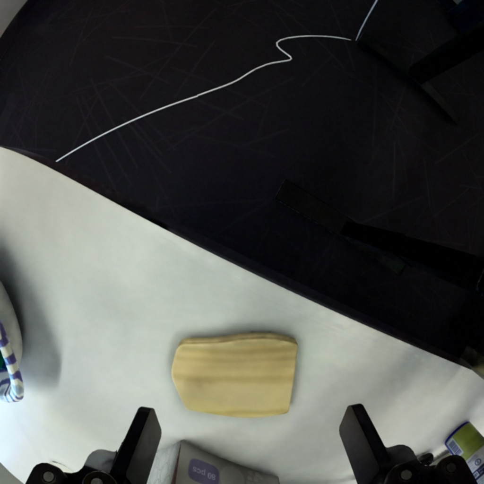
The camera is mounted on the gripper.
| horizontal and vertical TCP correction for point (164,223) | Left: 4 cm, up: 8 cm. |
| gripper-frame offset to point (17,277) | Left: 16 cm, up: 5 cm, forward: 3 cm. |
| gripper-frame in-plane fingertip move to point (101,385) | Left: 10 cm, down: 3 cm. |
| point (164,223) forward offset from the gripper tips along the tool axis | 4 cm. |
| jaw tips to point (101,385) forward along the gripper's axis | 3 cm. |
